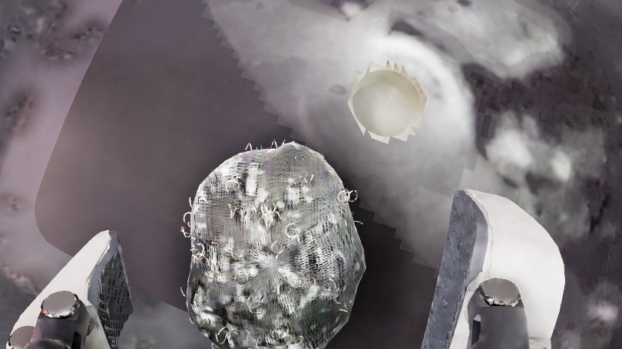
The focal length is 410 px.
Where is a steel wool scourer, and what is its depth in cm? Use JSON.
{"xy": [249, 257], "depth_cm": 9.8}
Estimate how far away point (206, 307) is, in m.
0.099
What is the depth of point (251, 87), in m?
0.153
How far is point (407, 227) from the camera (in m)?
0.142
